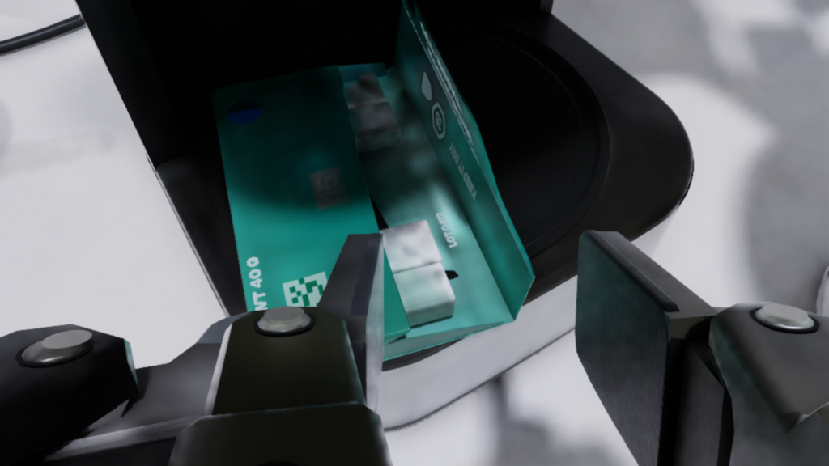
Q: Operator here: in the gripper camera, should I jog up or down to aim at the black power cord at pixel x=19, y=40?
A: up
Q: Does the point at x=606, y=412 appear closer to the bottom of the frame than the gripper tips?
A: yes
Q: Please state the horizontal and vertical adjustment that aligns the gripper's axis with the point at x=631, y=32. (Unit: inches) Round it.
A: right by 3 inches; up by 2 inches
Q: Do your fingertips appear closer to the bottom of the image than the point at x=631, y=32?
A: yes
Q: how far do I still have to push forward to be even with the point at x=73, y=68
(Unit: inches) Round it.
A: 7 inches
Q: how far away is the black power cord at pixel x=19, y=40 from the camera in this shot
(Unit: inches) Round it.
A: 11 inches
